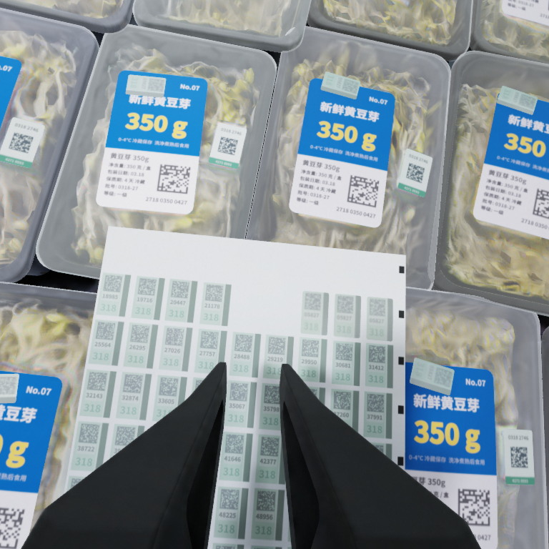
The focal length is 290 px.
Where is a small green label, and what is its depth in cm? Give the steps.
Position in the image: (319, 303)
Edge pixels: (313, 334), (316, 291)
Size in the image = sqrt((316 - 313)**2 + (334 - 291)**2) = 43 px
Actual size ~ 2.5 cm
Distance = focal length * actual size / size in the image = 290 * 2.5 / 43 = 16.9 cm
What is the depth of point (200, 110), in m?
0.190
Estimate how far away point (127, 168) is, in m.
0.181
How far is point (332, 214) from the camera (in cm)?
18.1
